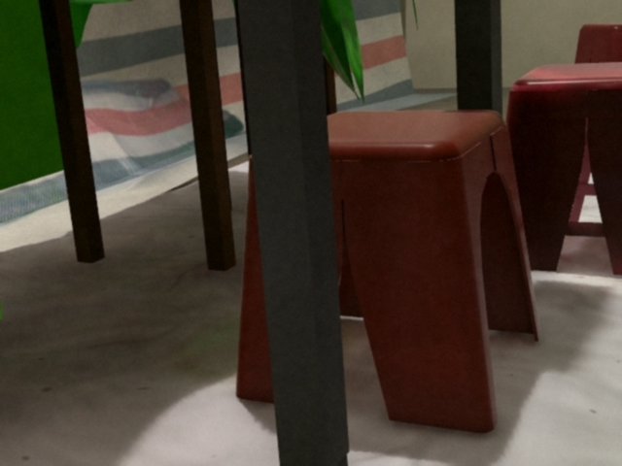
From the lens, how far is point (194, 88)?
4.080 feet

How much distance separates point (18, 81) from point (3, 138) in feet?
0.31

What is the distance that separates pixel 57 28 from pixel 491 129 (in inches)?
29.18

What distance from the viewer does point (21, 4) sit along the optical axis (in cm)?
134.4

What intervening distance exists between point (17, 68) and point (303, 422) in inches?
35.09

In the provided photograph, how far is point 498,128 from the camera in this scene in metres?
0.87

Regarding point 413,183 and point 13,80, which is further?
point 13,80

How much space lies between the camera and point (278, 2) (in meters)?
0.59

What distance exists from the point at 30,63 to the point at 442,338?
2.931 feet

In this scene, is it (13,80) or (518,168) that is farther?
(13,80)

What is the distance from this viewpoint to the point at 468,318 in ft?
2.48

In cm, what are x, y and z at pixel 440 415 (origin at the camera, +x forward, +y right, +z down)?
(78.2, 11.6, 16.3)

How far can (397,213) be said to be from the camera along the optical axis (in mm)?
755

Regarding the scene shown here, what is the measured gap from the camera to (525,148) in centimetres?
115.3

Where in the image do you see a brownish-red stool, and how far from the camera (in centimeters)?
(417,258), 75.7 centimeters

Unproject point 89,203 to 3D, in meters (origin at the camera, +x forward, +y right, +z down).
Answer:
(1.383, -0.349, -0.047)

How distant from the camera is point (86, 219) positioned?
54.26 inches

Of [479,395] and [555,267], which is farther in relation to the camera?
[555,267]
